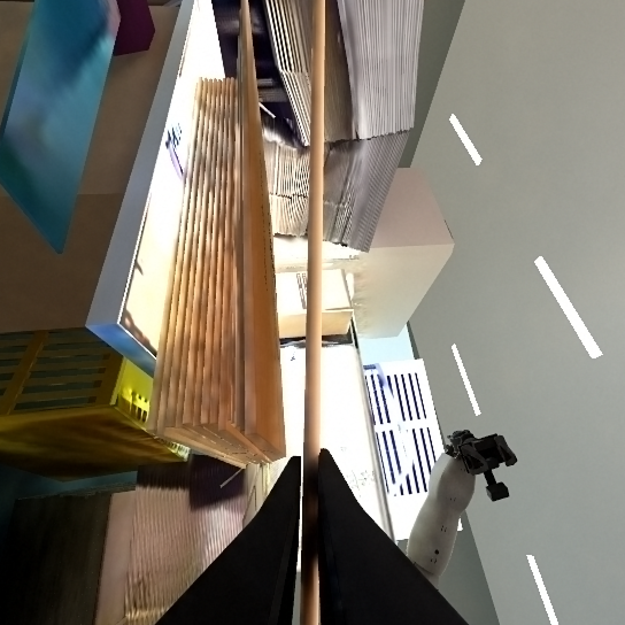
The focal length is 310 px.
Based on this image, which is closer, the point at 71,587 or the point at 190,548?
the point at 71,587

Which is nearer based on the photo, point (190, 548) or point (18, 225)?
point (18, 225)

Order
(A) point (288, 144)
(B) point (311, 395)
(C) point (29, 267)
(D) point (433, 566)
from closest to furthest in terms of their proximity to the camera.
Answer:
(B) point (311, 395) → (C) point (29, 267) → (D) point (433, 566) → (A) point (288, 144)

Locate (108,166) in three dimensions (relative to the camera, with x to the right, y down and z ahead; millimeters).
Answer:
(-200, -143, 314)

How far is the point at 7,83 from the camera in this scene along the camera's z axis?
38.4 centimetres

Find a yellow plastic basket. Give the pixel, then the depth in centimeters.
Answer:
(115, 447), 58.5 centimeters

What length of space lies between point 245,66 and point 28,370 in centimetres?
50.8

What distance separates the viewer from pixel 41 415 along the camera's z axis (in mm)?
444

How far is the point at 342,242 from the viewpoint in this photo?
1279 mm

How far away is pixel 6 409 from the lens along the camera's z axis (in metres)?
0.433

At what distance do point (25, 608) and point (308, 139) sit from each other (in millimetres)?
1164

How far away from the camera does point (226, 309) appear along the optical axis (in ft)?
0.819

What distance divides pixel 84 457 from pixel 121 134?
0.589m

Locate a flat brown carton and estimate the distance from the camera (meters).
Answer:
[315,176], 0.114 meters

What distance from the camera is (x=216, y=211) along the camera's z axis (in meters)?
0.300

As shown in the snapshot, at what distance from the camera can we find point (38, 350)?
491mm

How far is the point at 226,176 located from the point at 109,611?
0.752 meters

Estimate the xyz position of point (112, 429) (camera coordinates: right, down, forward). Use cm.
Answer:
(-32.5, 18.9, 51.4)

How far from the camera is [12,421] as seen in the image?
448 mm
